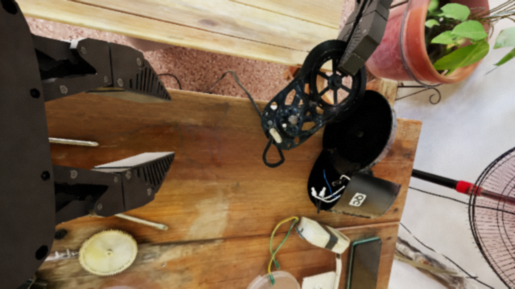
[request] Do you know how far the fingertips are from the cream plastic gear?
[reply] 23.5 cm
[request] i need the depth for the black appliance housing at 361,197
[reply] 33.3 cm
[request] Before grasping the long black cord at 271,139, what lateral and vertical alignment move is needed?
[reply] 10.6 cm right, then 1.7 cm down
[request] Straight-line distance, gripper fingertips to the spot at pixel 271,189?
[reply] 23.6 cm
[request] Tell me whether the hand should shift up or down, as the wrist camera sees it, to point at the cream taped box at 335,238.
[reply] Down
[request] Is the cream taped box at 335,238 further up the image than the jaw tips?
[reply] No
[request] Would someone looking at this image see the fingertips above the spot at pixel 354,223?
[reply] Yes
